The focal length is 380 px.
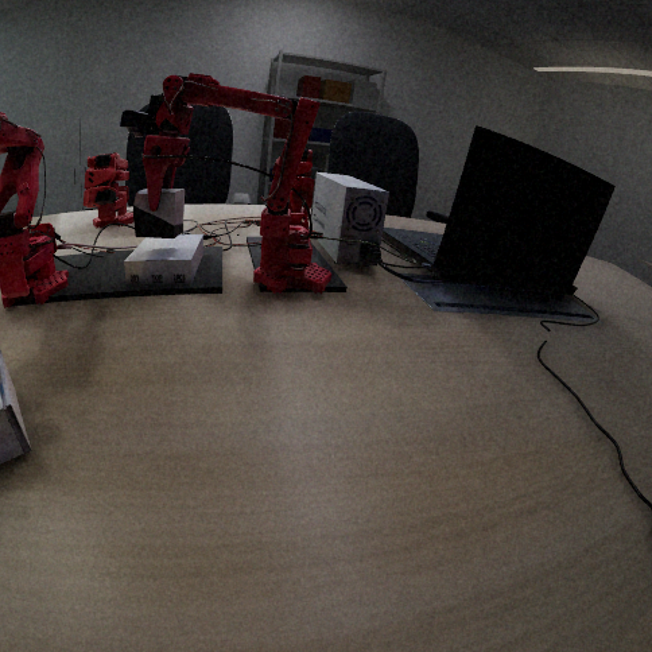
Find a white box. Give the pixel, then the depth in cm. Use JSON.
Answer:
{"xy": [170, 252], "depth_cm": 49.2}

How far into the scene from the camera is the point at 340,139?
5.235 ft

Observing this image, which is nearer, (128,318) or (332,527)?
(332,527)

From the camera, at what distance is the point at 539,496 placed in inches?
9.52

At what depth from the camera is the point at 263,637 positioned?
141mm

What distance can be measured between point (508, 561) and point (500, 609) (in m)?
0.037

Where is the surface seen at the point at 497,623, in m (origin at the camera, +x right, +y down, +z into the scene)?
(0.098, 0.162, 0.153)

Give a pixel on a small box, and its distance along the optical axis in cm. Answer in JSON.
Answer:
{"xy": [167, 218], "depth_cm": 46.1}

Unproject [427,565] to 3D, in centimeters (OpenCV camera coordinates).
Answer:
(6.1, 13.8, 18.9)

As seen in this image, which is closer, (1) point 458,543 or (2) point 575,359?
(1) point 458,543

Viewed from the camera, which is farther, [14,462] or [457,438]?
[457,438]

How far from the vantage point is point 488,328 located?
0.504 metres

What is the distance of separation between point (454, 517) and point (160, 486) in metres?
0.195

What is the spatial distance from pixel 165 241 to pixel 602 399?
63.6cm

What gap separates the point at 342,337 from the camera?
42.1cm

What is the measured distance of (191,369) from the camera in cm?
33.4

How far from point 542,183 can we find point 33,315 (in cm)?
81.5

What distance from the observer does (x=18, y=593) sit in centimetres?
12.4

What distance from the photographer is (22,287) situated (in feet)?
1.227
